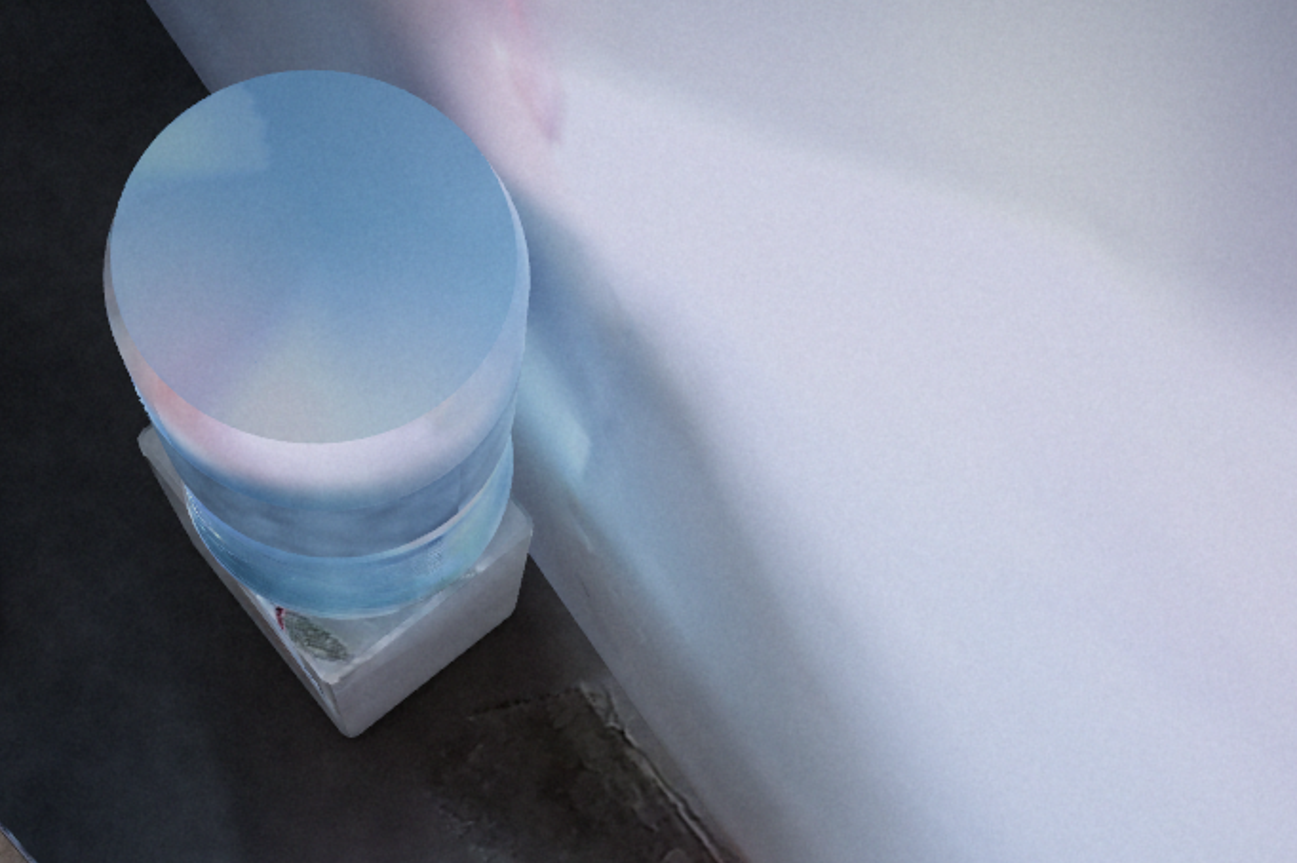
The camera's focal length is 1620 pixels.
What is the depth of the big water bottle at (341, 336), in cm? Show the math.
Real span ~ 25.8 cm
Opposite edges: (150, 419), (528, 256)
Span in pixels = sqrt((528 - 150)**2 + (419 - 256)**2) = 412 px
Distance = focal length * real span / span in pixels = 1620 * 25.8 / 412 = 101.4 cm
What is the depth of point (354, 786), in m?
1.722
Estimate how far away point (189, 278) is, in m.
0.997
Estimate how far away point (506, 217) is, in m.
1.025
